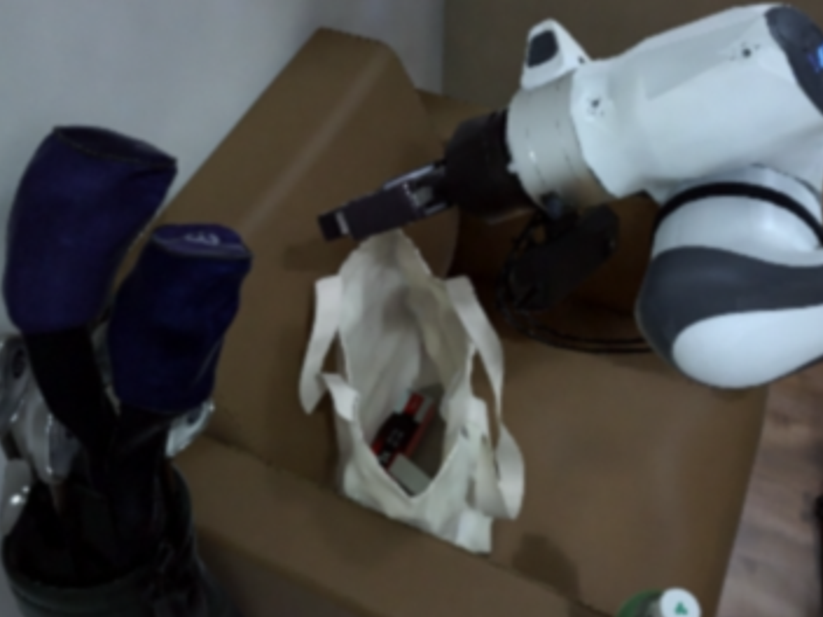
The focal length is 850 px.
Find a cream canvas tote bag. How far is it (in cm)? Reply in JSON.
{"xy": [452, 503], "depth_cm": 95.2}
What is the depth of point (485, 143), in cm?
56.1
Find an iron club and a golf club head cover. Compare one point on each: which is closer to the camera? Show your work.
Iron club: at (54, 454), depth ≈ 76.2 cm
Golf club head cover: at (155, 314), depth ≈ 66.1 cm
Compare the depths: 66.1 < 76.2
Closer: golf club head cover
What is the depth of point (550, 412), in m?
1.222
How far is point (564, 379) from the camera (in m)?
1.260
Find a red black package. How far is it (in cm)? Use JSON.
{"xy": [412, 412], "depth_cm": 120.9}
